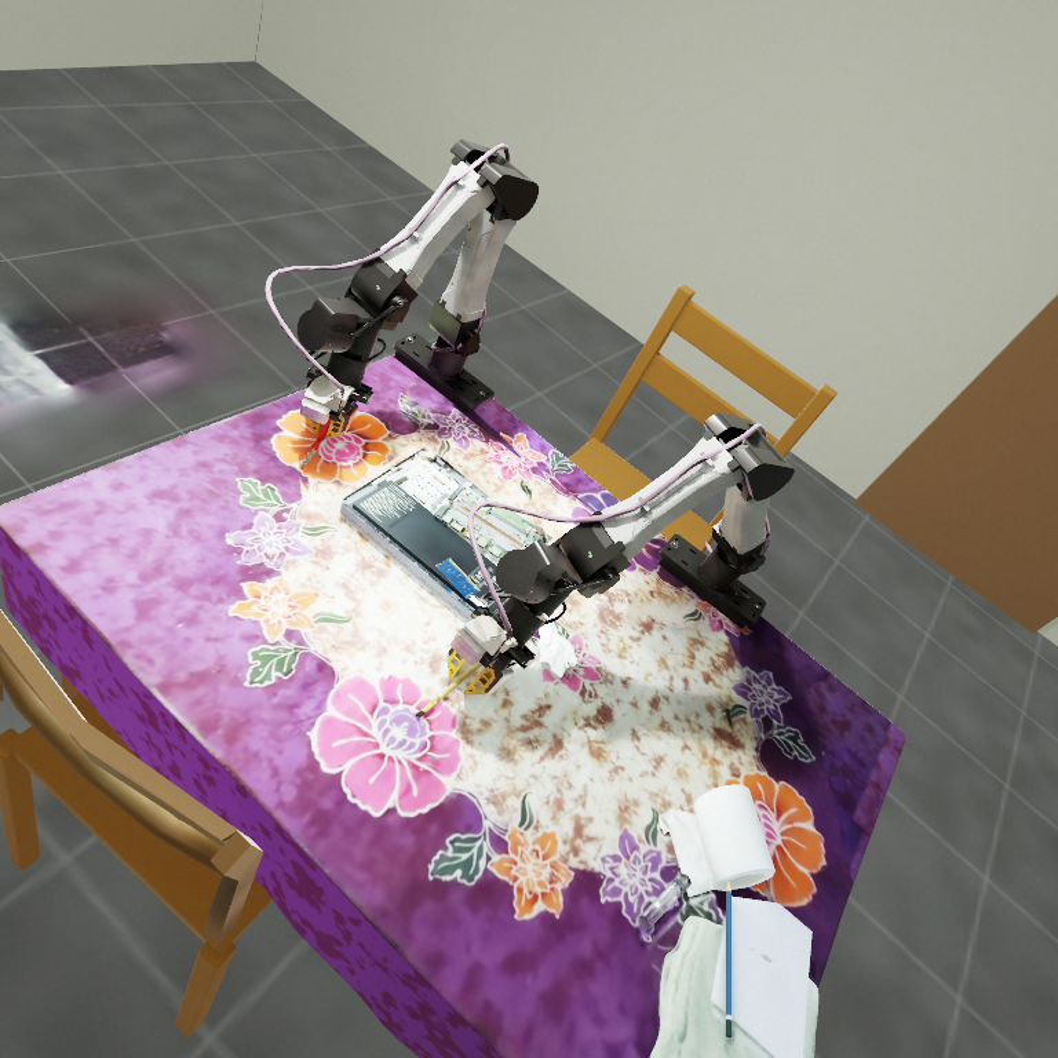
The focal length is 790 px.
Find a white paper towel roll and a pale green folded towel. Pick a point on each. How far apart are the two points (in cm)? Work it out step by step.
White paper towel roll: pixel (718, 850), depth ~ 98.3 cm
Pale green folded towel: pixel (683, 1022), depth ~ 84.2 cm
Gap in the image plane ~ 14.5 cm
Depth gap = 98.3 - 84.2 = 14.1 cm
Straight-line distance = sqrt(gap in the image plane**2 + depth gap**2) = sqrt(14.5**2 + 14.1**2) = 20.2 cm
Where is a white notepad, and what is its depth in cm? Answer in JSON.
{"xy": [781, 1024], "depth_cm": 87.5}
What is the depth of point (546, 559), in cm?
94.0
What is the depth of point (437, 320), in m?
1.357
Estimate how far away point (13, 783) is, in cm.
112.7
